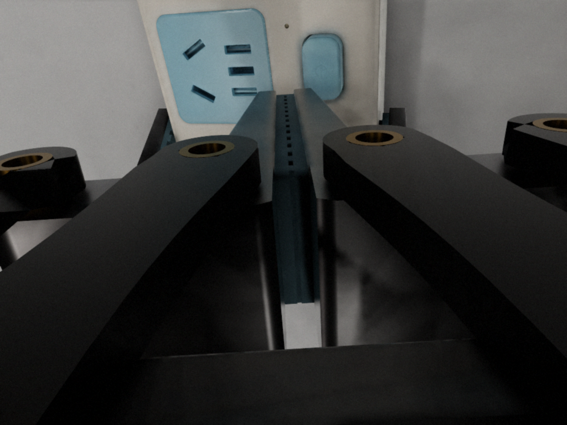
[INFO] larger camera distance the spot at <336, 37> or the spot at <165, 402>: the spot at <336, 37>
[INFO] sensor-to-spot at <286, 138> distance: 2.8 inches
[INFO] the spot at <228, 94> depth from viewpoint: 5.2 inches
